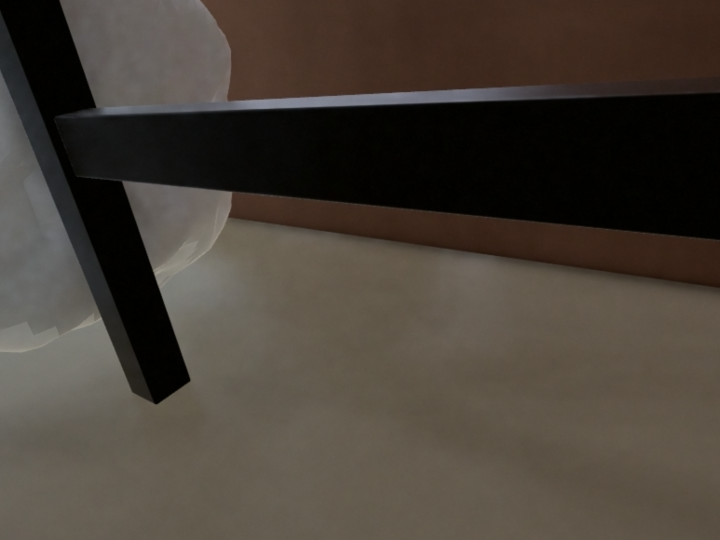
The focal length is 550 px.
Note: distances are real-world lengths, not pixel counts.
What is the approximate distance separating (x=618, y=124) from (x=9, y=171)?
1.017ft

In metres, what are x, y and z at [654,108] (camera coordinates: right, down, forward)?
(0.059, -0.032, 0.113)

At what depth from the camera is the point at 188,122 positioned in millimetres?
205

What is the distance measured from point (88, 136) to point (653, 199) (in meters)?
0.235

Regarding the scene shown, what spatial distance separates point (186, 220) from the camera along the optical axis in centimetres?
40.1

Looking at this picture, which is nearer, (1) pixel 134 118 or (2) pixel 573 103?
(2) pixel 573 103

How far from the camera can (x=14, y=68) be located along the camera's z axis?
0.259 m

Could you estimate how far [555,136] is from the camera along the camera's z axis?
0.417 feet

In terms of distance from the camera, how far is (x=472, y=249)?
0.466 metres

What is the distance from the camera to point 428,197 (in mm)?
155

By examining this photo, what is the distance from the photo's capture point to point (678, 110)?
0.111 meters

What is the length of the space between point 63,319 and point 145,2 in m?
0.209

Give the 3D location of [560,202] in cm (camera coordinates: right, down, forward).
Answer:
(4.8, -1.6, 13.3)

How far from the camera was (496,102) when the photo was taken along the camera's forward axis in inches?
5.22

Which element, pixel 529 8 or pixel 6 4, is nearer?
pixel 6 4

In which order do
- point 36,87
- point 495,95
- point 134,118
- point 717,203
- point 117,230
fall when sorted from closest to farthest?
point 717,203 → point 495,95 → point 134,118 → point 36,87 → point 117,230

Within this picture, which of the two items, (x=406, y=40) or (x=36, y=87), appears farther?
(x=406, y=40)

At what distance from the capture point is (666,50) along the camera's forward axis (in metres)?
0.328

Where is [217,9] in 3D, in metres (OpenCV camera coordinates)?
(-0.134, -0.244, 0.523)

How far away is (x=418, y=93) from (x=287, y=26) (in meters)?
0.369

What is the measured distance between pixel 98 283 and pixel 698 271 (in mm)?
375

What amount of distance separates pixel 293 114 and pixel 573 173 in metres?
0.086

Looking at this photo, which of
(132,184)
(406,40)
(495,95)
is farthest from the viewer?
(406,40)
